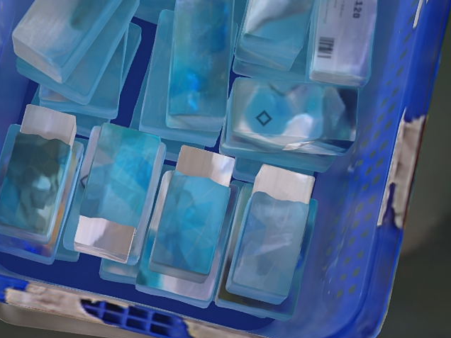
A gripper closing on the blue tissue packet near [109, 182] needs an opening of about 0.07 m.
The span of the blue tissue packet near [109, 182] along its longest direction is 0.10 m.
